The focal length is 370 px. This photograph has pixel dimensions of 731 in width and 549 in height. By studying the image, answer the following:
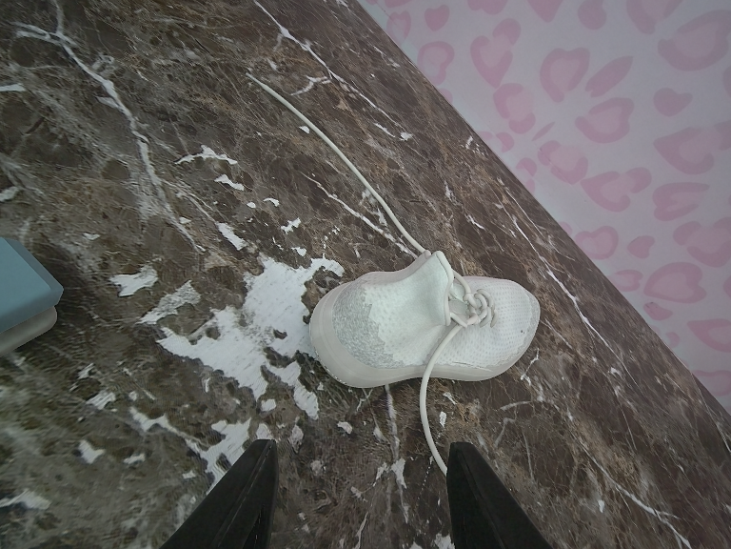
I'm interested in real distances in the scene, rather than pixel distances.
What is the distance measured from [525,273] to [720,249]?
29.9cm

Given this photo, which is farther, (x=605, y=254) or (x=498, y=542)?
(x=605, y=254)

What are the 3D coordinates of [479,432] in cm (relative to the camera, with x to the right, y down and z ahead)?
(9.3, 12.8, 30.0)

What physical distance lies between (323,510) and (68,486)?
127 mm

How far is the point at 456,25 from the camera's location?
53.0cm

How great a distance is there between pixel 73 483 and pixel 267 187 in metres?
0.22

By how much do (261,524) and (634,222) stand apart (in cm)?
63.5

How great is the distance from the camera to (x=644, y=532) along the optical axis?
1.150ft

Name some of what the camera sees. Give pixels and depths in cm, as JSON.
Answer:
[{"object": "white shoe lace", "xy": [422, 399], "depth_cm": 25.1}]

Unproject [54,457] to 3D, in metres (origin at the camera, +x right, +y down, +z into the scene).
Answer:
(-0.141, 0.083, 0.167)

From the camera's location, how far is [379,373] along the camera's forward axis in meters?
0.24

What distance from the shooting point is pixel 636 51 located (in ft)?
1.47

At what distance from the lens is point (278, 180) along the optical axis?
30.8 centimetres

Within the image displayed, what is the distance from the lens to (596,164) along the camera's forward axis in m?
0.53

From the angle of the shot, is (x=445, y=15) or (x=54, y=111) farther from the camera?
(x=445, y=15)

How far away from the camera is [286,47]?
399 mm

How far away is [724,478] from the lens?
47.7 cm

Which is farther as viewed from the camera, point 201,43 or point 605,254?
point 605,254
